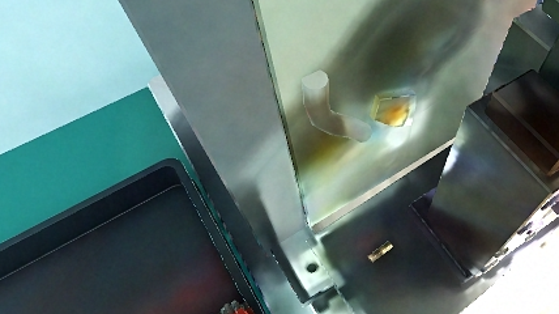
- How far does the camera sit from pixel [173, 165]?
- approximately 34.1 centimeters
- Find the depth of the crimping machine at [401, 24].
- approximately 17.0 centimeters
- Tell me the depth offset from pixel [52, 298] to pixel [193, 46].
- approximately -20.6 centimeters
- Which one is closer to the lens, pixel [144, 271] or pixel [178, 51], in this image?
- pixel [178, 51]
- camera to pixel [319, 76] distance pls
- approximately 16.6 centimeters
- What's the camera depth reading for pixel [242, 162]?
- approximately 18.6 centimeters
